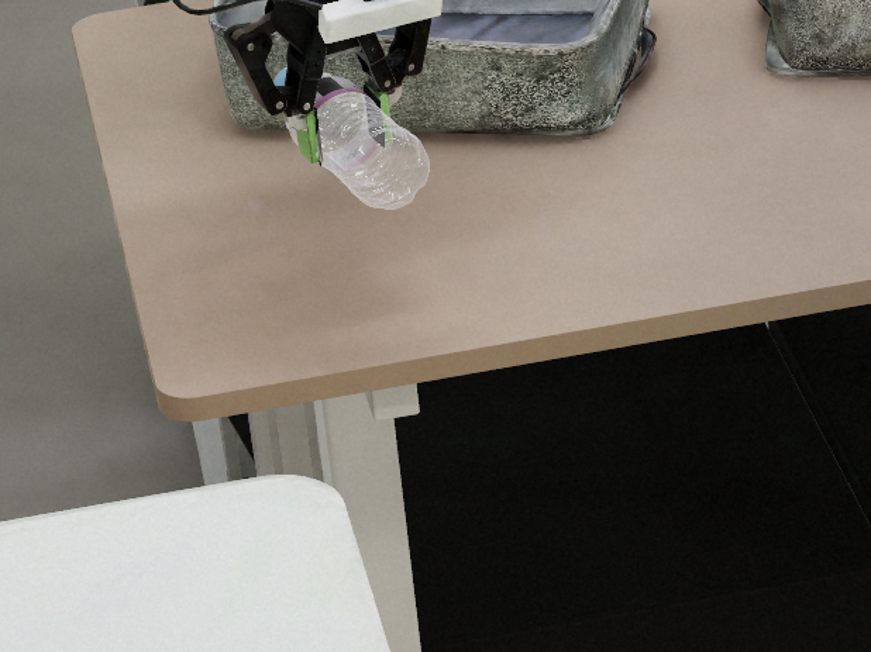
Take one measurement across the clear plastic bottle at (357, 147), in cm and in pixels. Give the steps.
True span ≈ 5.1 cm
Endpoints: (335, 174), (385, 115)
Span in pixels = √((385 − 335)² + (174 − 115)²) = 77 px
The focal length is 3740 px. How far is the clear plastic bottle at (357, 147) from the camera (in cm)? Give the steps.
Distance from the camera = focal length × true span / span in pixels = 3740 × 5.1 / 77 = 247.7 cm
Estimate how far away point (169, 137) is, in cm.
266.2
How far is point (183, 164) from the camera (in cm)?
262.2
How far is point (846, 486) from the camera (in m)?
3.30
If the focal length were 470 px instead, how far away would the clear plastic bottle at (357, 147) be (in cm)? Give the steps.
Distance from the camera = focal length × true span / span in pixels = 470 × 5.1 / 77 = 31.1 cm
